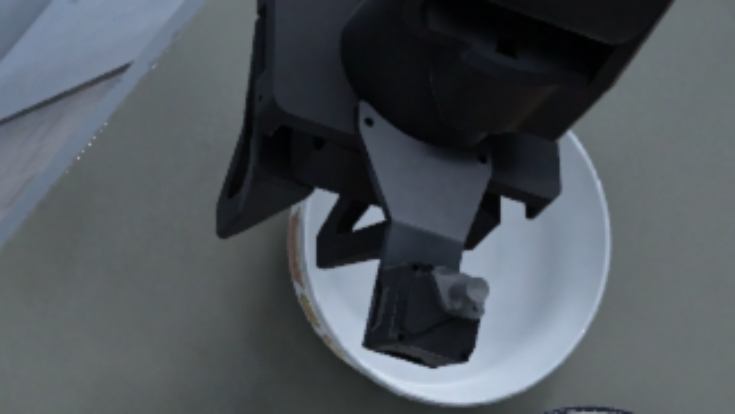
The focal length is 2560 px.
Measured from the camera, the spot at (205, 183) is 112 cm away.
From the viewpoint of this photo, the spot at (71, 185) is 110 cm away.
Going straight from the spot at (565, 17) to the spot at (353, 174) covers 9 cm.
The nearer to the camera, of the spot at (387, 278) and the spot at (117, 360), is the spot at (387, 278).
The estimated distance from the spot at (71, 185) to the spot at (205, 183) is 6 cm.
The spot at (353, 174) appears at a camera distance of 79 cm.
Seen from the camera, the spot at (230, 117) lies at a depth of 112 cm.
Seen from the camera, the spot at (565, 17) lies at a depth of 74 cm.
